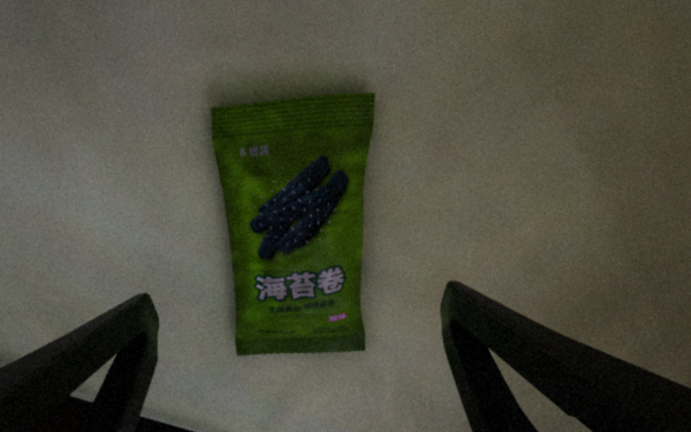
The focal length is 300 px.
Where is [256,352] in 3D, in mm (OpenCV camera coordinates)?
(-58, 86, 177)

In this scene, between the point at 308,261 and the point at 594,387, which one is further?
the point at 308,261

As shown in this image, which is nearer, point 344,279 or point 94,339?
point 94,339

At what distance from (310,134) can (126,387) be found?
0.12 meters

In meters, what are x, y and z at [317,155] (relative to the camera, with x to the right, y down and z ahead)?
(-0.016, -0.029, 0.142)

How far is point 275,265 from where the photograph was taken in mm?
147

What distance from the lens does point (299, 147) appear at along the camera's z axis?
14.1 centimetres

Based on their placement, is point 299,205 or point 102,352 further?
point 299,205

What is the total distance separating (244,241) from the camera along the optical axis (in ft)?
0.47

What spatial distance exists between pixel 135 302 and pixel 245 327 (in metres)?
0.09

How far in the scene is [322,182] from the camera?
0.14 metres

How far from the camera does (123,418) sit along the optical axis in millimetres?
69

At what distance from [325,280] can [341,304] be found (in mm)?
20

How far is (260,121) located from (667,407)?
14.4cm

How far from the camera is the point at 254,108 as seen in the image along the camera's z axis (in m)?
0.13

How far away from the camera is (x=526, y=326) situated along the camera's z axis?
0.07m

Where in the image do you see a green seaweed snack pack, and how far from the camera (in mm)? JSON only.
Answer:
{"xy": [279, 165], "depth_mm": 137}

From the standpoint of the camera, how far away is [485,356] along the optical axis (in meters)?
0.09
